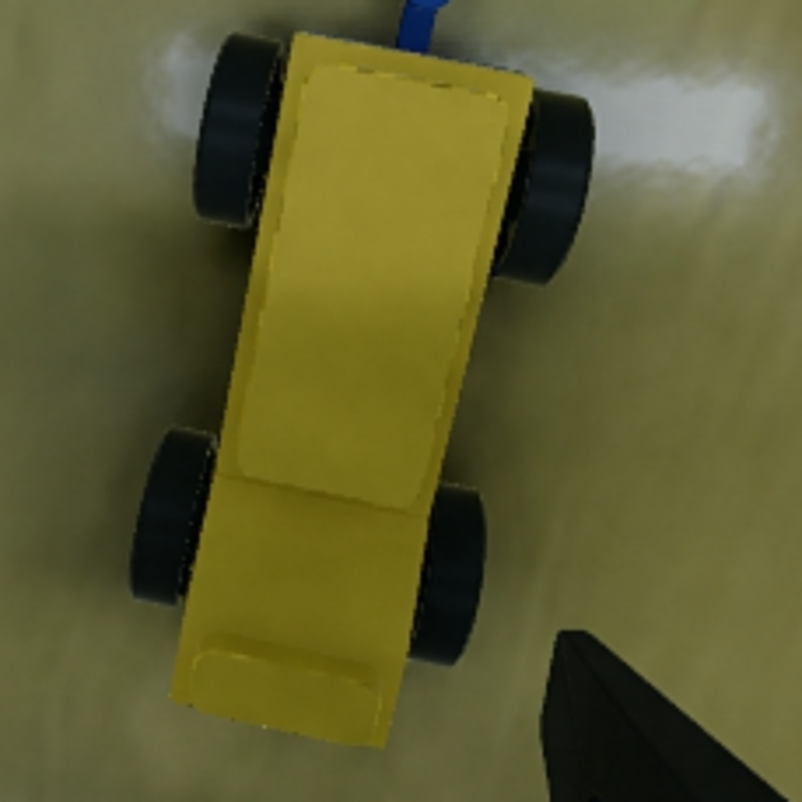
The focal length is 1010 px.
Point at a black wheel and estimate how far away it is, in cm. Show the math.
Location: (236, 89)
Edges: (219, 223), (256, 35)
Span in pixels = sqrt((256 - 219)**2 + (223 - 35)**2) = 192 px
Physical span ~ 2.6 cm
Distance from the camera = focal length * physical span / span in pixels = 1010 * 2.6 / 192 = 13.7 cm
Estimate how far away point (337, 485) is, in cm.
13.8
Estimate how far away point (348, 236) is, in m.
0.130
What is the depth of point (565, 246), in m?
0.133
